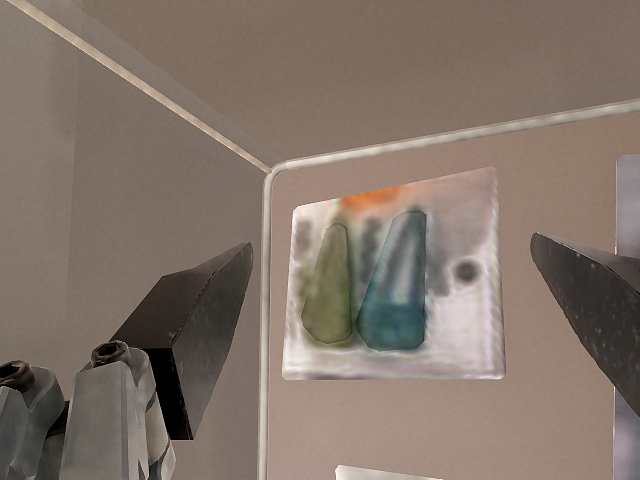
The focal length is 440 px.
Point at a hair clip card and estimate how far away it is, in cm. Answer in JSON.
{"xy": [419, 250], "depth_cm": 13.4}
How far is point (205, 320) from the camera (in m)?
0.09
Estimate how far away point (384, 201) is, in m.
0.14
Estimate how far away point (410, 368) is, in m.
0.13
